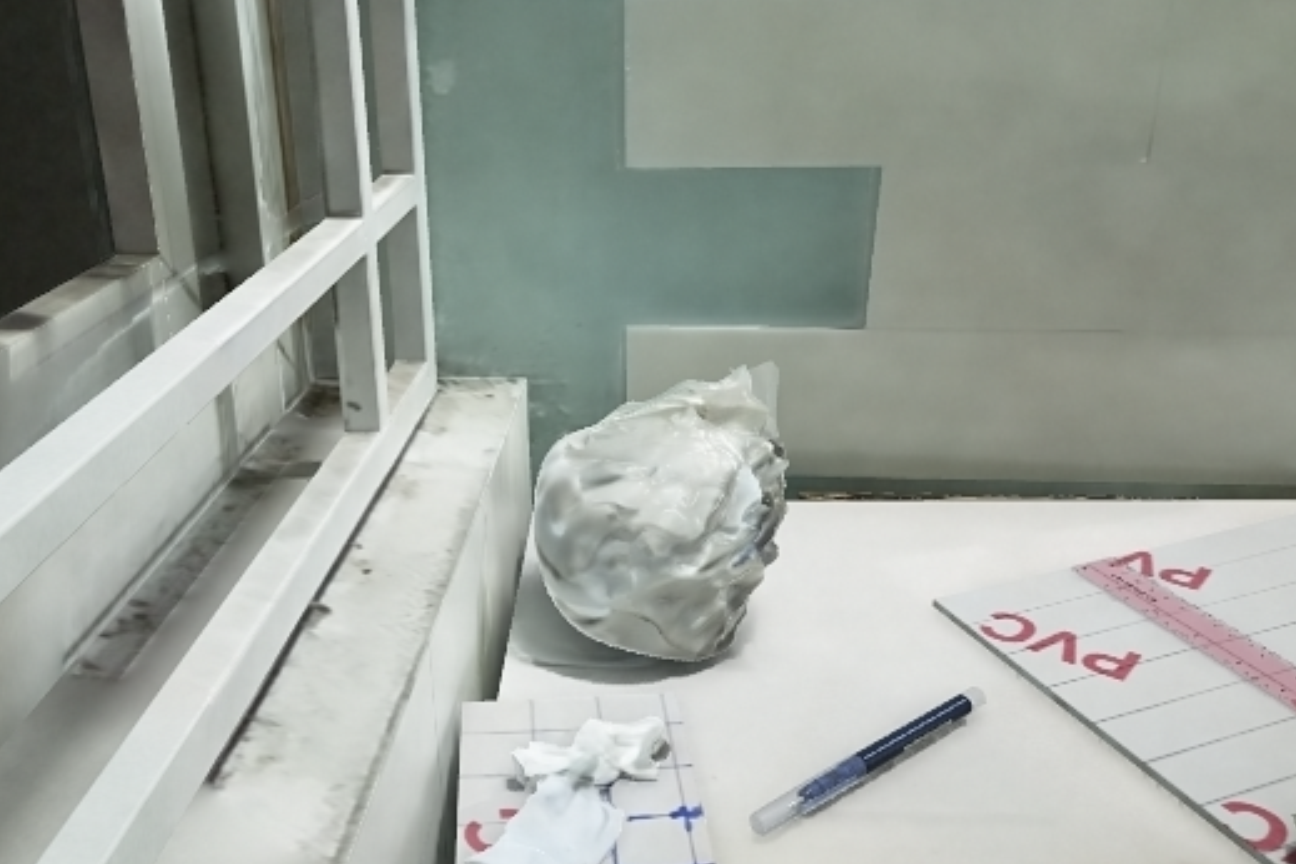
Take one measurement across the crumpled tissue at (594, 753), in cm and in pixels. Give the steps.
Physical size ≈ 7.1 cm
Edges: (512, 757), (671, 750)
Apparent size = √((671 − 512)² + (757 − 750)²) = 159 px
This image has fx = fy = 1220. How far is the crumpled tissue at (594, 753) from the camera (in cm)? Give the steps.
Distance from the camera = focal length × physical size / apparent size = 1220 × 7.1 / 159 = 54.5 cm
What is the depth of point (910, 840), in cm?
48.7
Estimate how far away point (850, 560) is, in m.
0.700
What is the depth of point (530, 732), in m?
0.552
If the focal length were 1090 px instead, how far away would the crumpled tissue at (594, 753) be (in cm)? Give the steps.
Distance from the camera = focal length × physical size / apparent size = 1090 × 7.1 / 159 = 48.7 cm
